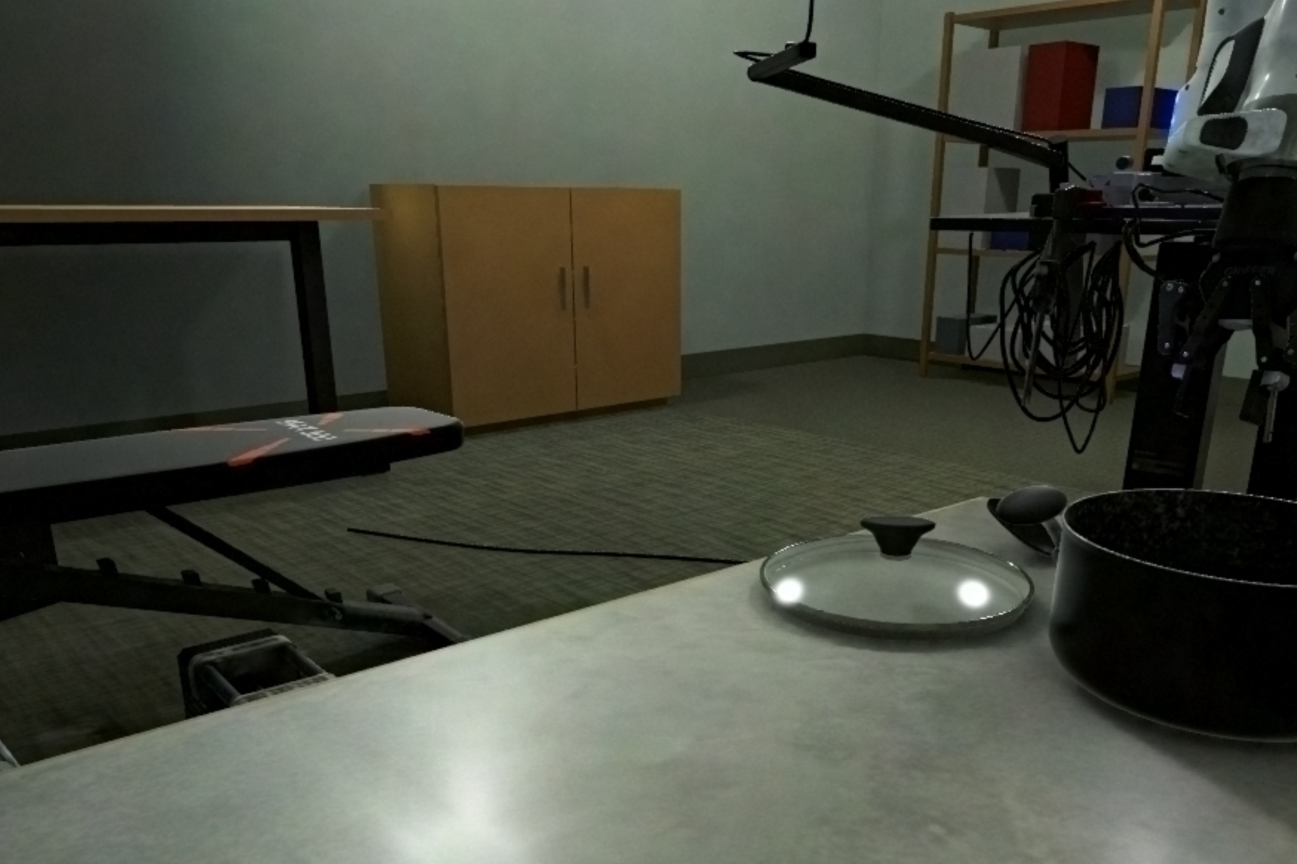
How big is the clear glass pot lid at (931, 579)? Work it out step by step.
Physical size ≈ 23.2 cm
Edge pixels: (760, 569), (1034, 585)
Size in pixels = sqrt((1034 - 760)^2 + (585 - 569)^2) = 274 px
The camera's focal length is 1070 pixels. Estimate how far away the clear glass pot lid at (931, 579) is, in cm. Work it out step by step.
Depth = focal length * physical size / size in pixels = 1070 * 23.2 / 274 = 90.6 cm
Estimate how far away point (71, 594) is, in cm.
154.1
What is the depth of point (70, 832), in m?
0.571
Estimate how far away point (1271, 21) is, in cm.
79.4
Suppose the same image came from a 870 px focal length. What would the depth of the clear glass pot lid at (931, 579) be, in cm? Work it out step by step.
Depth = focal length * physical size / size in pixels = 870 * 23.2 / 274 = 73.7 cm
